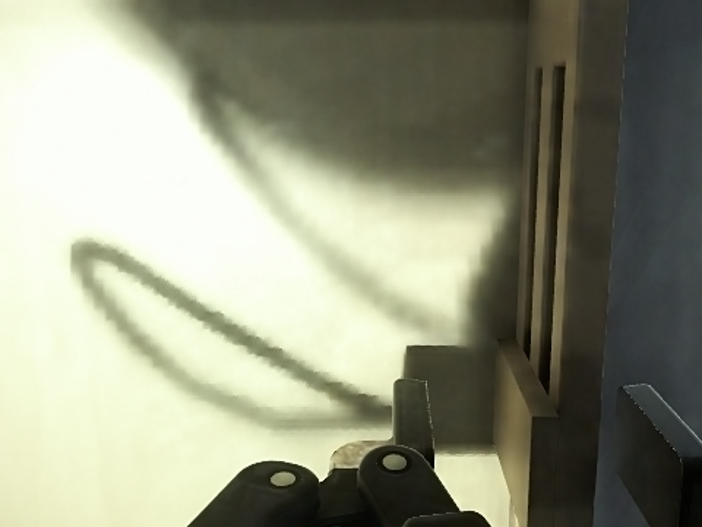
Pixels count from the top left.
The distance from the camera to point <161, 258> is 7 inches.
The distance from the camera to point <2, 486> is 8 inches.
The distance from the camera to point <225, 173> is 7 inches.
The distance from the camera to point <6, 84> is 7 inches.
